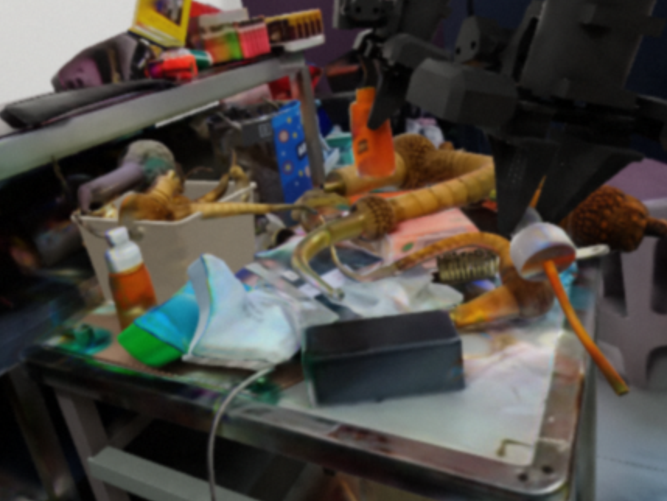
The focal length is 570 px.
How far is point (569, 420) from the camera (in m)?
0.416
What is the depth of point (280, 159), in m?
0.839
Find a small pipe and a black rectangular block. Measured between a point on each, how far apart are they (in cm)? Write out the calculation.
Small pipe: pixel (515, 288), depth ≈ 53.4 cm
Black rectangular block: pixel (363, 374), depth ≈ 46.8 cm
Offset across the image ≈ 16.3 cm
Depth offset = 53.4 - 46.8 = 6.6 cm
Distance = √(offset across the image² + depth offset²) = √(16.3² + 6.6²) = 17.6 cm
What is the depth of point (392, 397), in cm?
47.3
